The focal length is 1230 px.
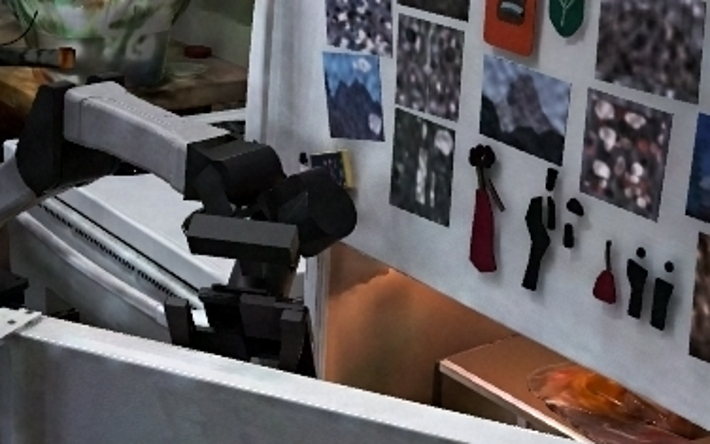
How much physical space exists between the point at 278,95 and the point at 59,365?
389mm

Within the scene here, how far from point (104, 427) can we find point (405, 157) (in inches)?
14.15

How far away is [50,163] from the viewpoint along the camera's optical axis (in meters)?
1.284

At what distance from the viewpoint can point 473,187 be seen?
3.554ft

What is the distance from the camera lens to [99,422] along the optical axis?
105.2 cm

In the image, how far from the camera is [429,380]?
1.537 meters

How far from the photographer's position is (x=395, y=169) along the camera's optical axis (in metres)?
1.161

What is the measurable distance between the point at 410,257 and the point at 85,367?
317 millimetres

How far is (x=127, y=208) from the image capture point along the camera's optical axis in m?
1.934

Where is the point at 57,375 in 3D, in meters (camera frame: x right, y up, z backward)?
(-0.249, -0.129, -1.054)

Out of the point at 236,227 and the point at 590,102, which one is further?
the point at 236,227

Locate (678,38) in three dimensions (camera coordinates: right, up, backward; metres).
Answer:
(0.233, 0.132, -0.879)

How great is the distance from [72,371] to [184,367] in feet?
0.337

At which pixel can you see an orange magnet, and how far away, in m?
[516,2], 0.994 m

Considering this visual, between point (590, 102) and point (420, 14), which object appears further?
point (420, 14)

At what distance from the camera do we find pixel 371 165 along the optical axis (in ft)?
3.912

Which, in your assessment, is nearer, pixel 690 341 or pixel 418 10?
pixel 690 341

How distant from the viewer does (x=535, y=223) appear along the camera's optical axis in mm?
1023
